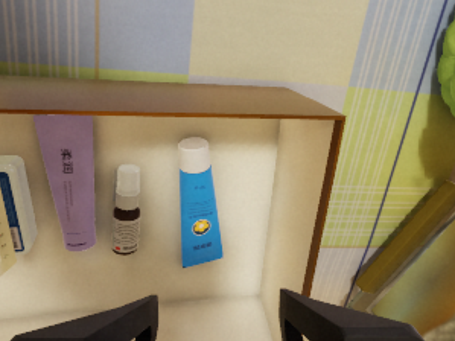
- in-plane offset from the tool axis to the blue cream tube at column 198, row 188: left by 2 cm / up by 1 cm
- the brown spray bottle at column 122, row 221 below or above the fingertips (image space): above
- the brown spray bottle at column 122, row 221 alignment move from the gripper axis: left by 9 cm / down by 2 cm
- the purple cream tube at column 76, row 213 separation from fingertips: 20 cm
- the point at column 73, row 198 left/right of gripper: left
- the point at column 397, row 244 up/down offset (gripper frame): down by 7 cm
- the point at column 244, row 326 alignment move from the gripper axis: right by 2 cm / down by 14 cm
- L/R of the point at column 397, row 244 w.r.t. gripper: right
